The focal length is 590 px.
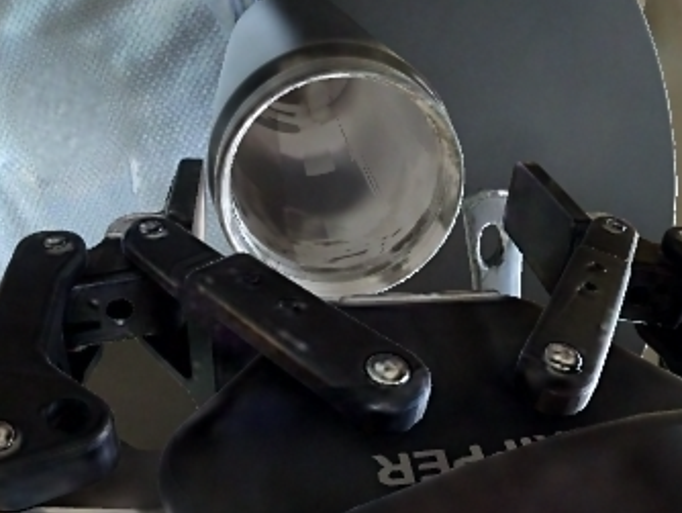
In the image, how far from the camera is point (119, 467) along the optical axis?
7.1 cm

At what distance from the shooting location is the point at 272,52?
0.569 feet

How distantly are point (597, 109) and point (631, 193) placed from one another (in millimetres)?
82

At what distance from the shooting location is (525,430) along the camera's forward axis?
0.246ft

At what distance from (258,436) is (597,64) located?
1.273 ft

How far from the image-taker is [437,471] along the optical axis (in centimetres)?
6.9

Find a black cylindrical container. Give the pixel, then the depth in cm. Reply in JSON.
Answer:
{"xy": [297, 191], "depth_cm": 26.2}

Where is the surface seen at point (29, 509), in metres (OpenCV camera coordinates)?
(-0.038, 0.034, 0.063)

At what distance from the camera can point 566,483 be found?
0.038 metres

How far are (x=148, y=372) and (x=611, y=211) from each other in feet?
1.321

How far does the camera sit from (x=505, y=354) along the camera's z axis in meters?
0.089

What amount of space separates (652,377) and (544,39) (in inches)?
13.09

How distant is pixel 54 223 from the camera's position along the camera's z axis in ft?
1.279

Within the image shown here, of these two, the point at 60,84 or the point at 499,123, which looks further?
the point at 499,123

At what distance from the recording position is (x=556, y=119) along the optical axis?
39.1cm

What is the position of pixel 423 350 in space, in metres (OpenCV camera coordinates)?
(0.013, 0.014, 0.089)

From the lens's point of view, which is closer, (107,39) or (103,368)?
(107,39)

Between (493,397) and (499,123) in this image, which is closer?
(493,397)
